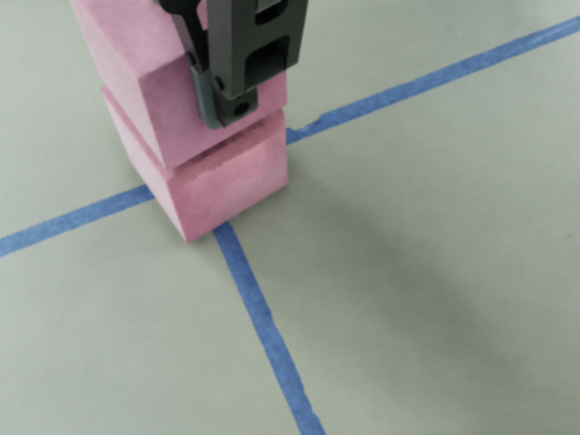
Along the viewing direction, how far away is the spot at pixel <26, 62>? -> ~15.5 inches
How far into the scene is the spot at pixel <518, 337>, counting from the camera? -> ~12.5 inches
Measure the spot at pixel <446, 102> to the spot at pixel <326, 371>, straight line. -> ~6.3 inches
How much more distant than the spot at pixel <146, 98> is the spot at pixel <446, 102>? -> ~5.6 inches
